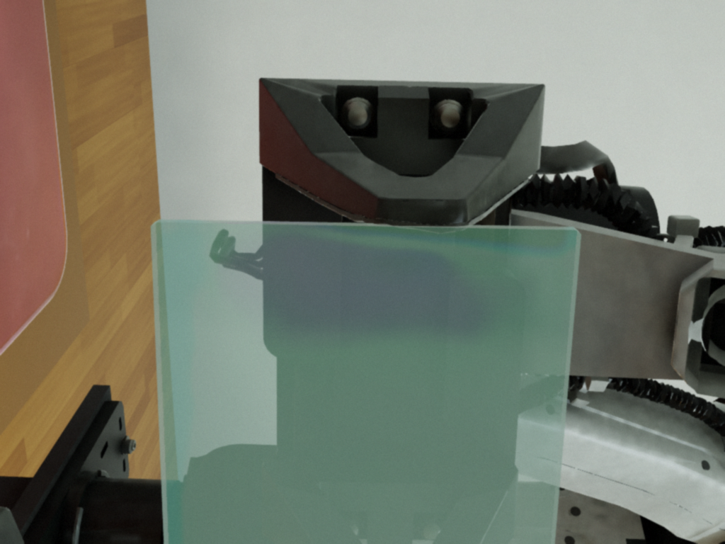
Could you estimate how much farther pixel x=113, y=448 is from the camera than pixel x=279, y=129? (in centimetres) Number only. 38.4
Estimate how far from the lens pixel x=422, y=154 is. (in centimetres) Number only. 18.5
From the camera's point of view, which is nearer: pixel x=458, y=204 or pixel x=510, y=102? pixel x=458, y=204
